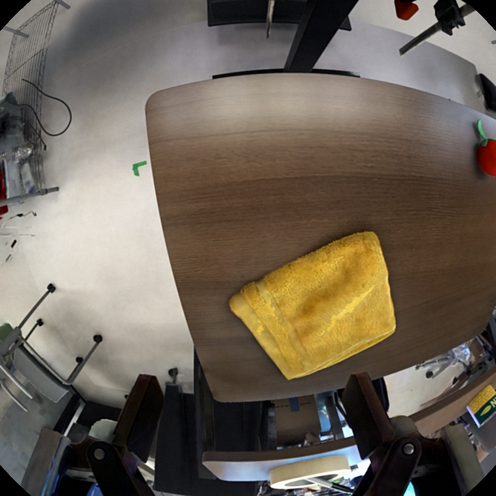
lateral correction for the red tomato seen at 487,155 - Right
pre-approach fingertip alignment for the point at 309,111 - Right by 5.6 cm / up by 15.3 cm
the yellow towel seen at 329,295 horizontal offset from tool tip - Right by 8.1 cm
L/R of the point at 292,141 w.r.t. gripper - Right
L/R offset from the fingertips to the point at 196,288 - Left by 6.0 cm
